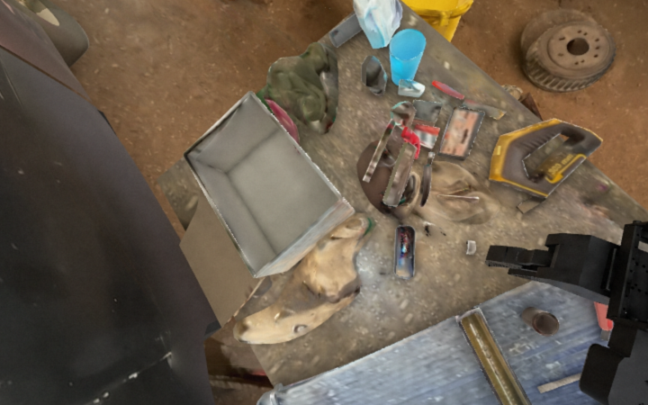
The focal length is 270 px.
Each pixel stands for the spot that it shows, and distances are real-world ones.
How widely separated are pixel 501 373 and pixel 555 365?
8.8 cm

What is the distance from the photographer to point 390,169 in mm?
557

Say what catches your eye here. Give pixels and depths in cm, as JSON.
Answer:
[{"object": "long narrow channel", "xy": [475, 320], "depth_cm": 46.3}, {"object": "socket", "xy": [541, 320], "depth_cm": 44.5}, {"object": "crumpled beige cloth", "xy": [337, 285], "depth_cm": 54.9}, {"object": "grey metal box", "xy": [295, 207], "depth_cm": 62.1}]

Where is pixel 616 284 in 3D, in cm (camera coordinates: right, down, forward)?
(27.6, 7.8, 26.1)

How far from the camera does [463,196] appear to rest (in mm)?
544

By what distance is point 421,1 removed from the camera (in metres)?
1.282

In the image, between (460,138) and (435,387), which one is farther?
(460,138)

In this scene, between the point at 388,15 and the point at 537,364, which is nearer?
the point at 537,364

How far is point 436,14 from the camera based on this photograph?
0.939 meters

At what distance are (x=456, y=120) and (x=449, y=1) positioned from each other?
1.067 meters

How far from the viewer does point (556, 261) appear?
0.978 feet

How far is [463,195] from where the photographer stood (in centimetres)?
54.7

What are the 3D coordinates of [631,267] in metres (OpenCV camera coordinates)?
(0.285, 0.061, 0.257)

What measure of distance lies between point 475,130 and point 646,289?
0.354 metres

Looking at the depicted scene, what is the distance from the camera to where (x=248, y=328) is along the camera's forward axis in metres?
0.580

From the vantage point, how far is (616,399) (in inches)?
8.91

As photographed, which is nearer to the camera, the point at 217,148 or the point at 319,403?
the point at 319,403

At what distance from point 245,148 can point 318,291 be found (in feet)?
1.231
